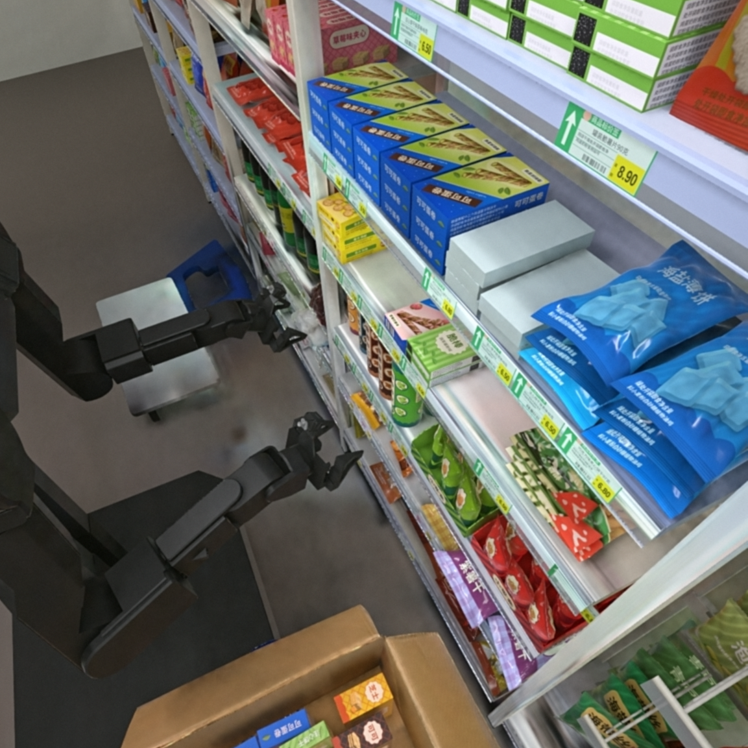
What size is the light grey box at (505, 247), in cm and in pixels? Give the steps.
Physical span ≈ 16.1 cm
Edges: (460, 265), (581, 219)
Apparent span = sqrt((581 - 460)^2 + (265 - 219)^2) = 129 px
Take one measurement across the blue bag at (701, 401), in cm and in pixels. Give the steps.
Physical span ≈ 10.2 cm
Edges: (680, 355), (730, 462)
Apparent span = sqrt((730 - 680)^2 + (462 - 355)^2) = 118 px
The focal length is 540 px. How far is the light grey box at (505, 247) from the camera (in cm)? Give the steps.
Depth = focal length * physical span / apparent span = 540 * 16.1 / 129 = 67.4 cm
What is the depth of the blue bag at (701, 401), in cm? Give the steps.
Depth = focal length * physical span / apparent span = 540 * 10.2 / 118 = 46.7 cm
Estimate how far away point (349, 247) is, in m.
1.106
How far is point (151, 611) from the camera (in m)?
0.758
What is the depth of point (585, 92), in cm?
40.6
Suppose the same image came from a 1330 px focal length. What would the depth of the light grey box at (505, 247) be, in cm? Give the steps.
Depth = focal length * physical span / apparent span = 1330 * 16.1 / 129 = 166.0 cm
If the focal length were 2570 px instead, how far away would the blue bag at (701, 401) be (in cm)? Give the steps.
Depth = focal length * physical span / apparent span = 2570 * 10.2 / 118 = 222.2 cm
